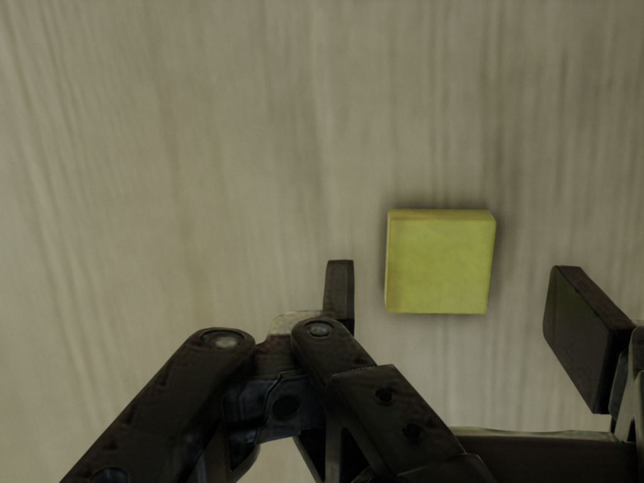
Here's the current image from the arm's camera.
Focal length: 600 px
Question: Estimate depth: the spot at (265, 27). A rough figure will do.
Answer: About 17 centimeters

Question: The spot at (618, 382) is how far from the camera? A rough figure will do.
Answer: About 12 centimeters

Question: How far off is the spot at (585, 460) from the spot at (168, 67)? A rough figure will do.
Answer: About 14 centimeters

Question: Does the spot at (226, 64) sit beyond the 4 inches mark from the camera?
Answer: Yes

